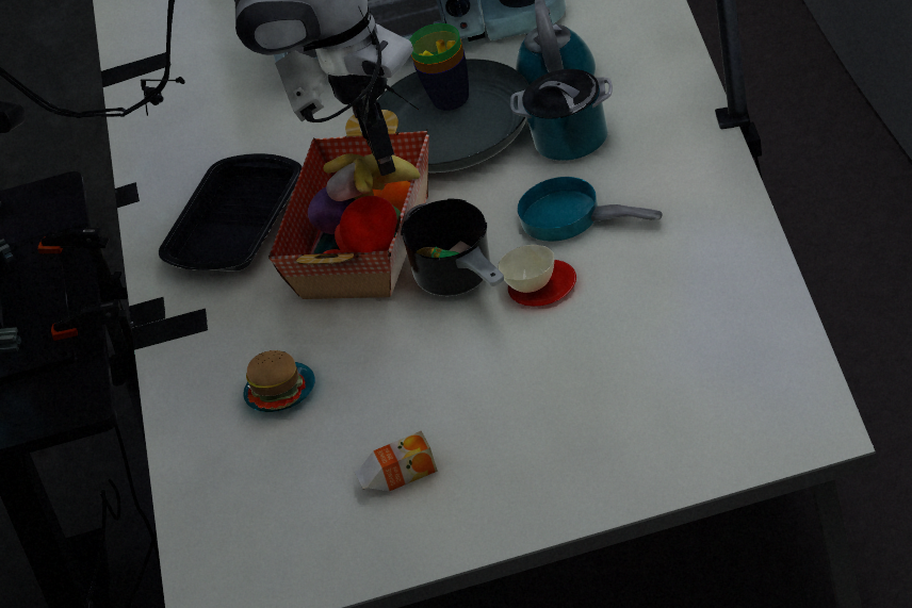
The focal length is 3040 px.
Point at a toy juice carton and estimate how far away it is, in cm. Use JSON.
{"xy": [391, 466], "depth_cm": 389.4}
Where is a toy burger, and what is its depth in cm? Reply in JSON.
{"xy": [264, 382], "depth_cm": 404.6}
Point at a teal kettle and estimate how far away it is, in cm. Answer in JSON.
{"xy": [557, 60], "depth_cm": 447.6}
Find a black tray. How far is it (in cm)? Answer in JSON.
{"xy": [245, 210], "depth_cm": 445.5}
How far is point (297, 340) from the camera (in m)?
4.197
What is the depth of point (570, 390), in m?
3.998
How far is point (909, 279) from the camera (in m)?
5.223
